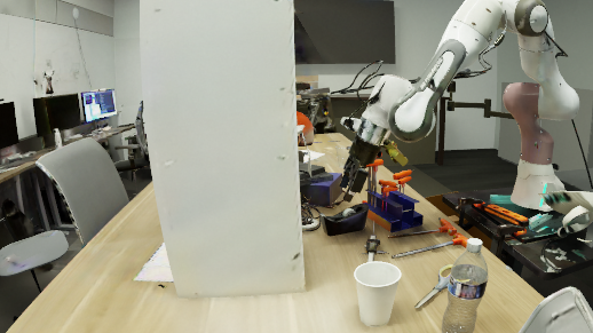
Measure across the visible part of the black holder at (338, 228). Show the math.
Physical size: about 14.0 cm
Opposite edges: (323, 226), (367, 215)
Size in pixels = sqrt((367 - 323)^2 + (226 - 215)^2) = 45 px
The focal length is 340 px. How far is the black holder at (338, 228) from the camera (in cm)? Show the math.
Depth = focal length * physical size / size in pixels = 340 * 14.0 / 45 = 105.8 cm
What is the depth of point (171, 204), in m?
0.629
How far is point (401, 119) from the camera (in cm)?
70.5
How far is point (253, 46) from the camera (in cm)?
57.6
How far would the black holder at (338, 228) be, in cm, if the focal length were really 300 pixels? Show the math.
Depth = focal length * physical size / size in pixels = 300 * 14.0 / 45 = 93.3 cm
